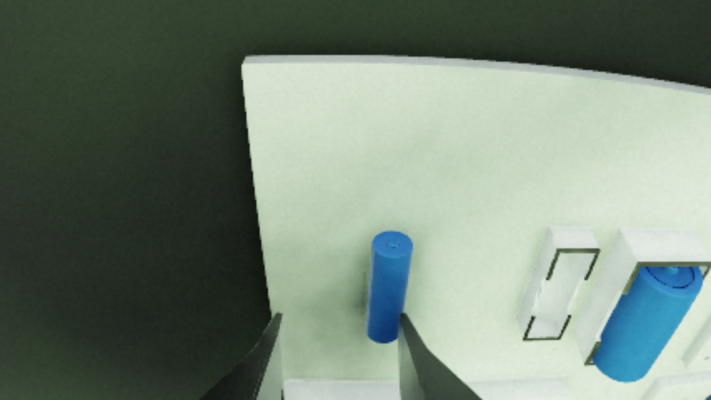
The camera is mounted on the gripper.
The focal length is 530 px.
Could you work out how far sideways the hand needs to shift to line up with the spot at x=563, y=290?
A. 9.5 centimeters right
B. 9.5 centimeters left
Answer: A. 9.5 centimeters right
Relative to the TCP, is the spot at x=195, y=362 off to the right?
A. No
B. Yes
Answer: A. No
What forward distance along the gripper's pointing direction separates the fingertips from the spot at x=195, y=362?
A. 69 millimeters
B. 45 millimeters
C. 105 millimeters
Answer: B. 45 millimeters
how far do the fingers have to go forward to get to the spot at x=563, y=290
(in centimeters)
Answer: 0.8 centimeters
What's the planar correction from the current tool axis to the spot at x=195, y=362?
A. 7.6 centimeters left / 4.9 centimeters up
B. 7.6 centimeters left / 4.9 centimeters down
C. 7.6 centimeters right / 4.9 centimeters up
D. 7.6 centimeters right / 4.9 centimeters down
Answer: B. 7.6 centimeters left / 4.9 centimeters down
